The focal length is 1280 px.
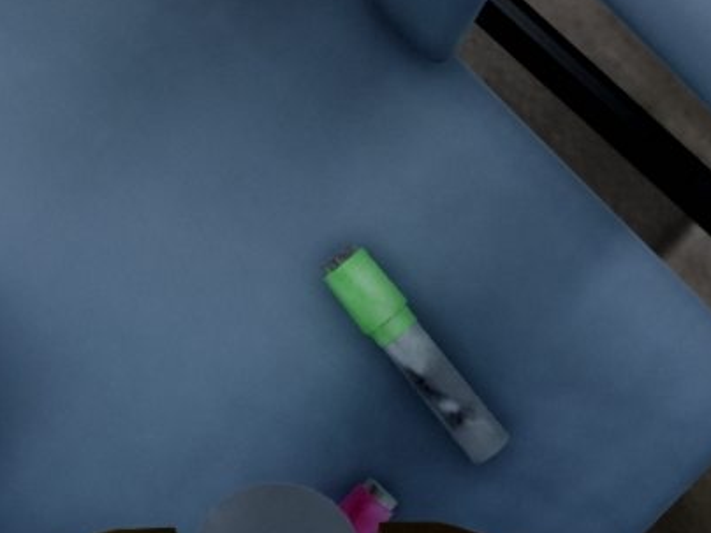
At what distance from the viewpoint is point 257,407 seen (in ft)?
1.63

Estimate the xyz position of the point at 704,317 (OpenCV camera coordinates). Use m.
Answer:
(0.139, 0.020, 0.519)

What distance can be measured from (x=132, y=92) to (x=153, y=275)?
0.233 feet

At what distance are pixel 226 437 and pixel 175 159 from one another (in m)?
0.11

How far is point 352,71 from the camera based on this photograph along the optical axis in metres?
0.50

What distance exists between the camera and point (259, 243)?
19.55 inches

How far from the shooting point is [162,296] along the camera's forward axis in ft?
1.62

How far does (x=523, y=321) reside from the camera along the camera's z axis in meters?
0.50

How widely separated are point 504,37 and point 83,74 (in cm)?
20.0

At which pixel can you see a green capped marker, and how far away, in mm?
[451, 403], 487 mm

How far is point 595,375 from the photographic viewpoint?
507 millimetres

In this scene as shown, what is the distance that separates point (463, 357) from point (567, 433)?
50 mm

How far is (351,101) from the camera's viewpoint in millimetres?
498

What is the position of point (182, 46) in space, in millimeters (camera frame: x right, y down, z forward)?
(-67, -85, 493)

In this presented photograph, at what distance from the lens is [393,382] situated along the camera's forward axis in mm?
501
